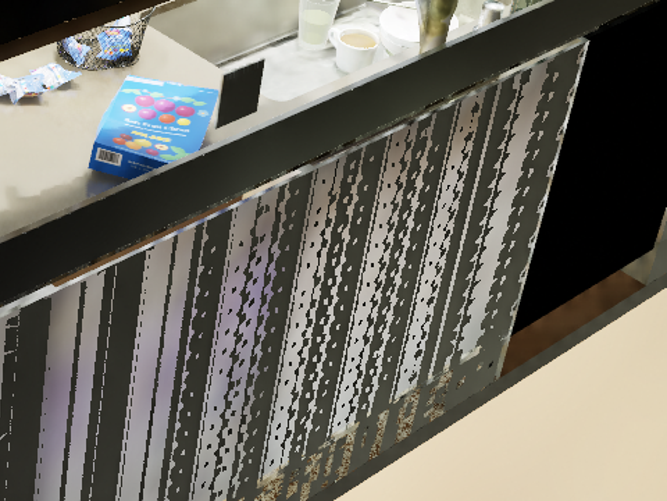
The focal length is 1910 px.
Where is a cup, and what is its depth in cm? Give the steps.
Pixel: (352, 42)
Endpoints: (336, 50), (376, 50)
Size in pixels = 376 − 336 = 40 px
True size ≈ 8.3 cm
Depth = focal length × true size ÷ size in pixels = 1910 × 8.3 ÷ 40 = 396.3 cm
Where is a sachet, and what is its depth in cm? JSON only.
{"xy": [36, 82], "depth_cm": 336.6}
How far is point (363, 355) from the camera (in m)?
3.878
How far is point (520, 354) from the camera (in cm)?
450.2
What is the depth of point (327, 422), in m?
3.890
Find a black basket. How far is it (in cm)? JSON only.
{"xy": [136, 52], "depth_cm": 350.5}
